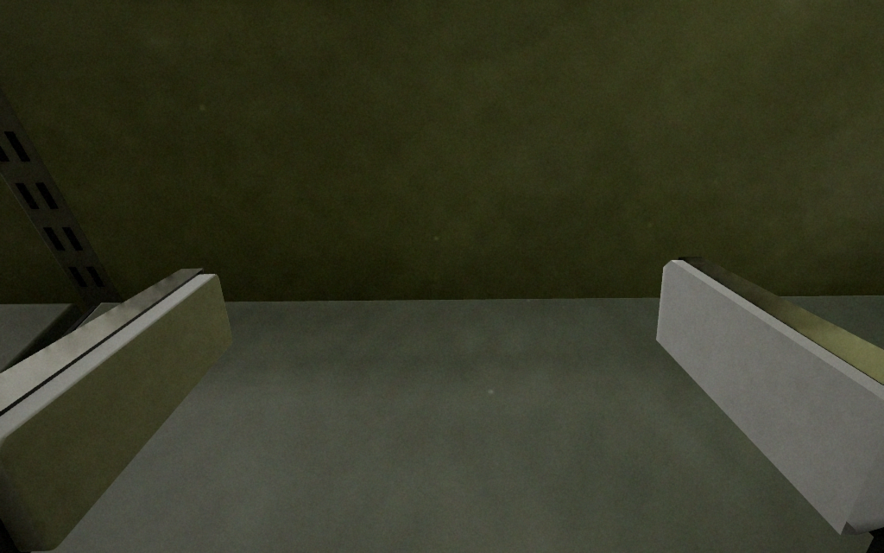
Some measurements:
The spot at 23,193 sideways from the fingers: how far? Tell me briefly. From here, 20.7 centimeters left.
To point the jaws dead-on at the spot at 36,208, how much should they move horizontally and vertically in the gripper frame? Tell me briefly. Go 20.5 centimeters left and 1.5 centimeters down.
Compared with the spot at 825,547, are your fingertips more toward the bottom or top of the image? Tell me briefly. The fingertips are nearer the top of the image than the spot at 825,547.
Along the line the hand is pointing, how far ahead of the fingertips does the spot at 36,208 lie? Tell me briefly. The spot at 36,208 is 14.8 centimeters ahead.
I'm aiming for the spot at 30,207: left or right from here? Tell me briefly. left
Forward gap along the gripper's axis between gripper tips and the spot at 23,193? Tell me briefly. It's 14.5 centimeters.
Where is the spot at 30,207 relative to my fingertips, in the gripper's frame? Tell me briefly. Move 20.8 centimeters left, 1.4 centimeters down and 14.7 centimeters forward.
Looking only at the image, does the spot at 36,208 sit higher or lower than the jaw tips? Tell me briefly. In the image, the spot at 36,208 appears higher than the jaw tips.
